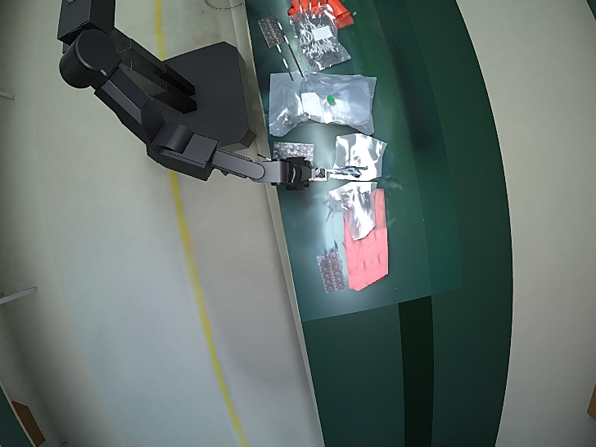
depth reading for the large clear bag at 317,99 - 0.95 metres.
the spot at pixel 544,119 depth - 1.62 metres.
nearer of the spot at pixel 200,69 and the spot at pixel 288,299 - The spot at pixel 200,69.
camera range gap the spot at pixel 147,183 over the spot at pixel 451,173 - 0.88 metres.
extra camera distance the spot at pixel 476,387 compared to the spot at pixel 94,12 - 0.52 metres.
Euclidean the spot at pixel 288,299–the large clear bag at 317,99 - 1.25 metres.
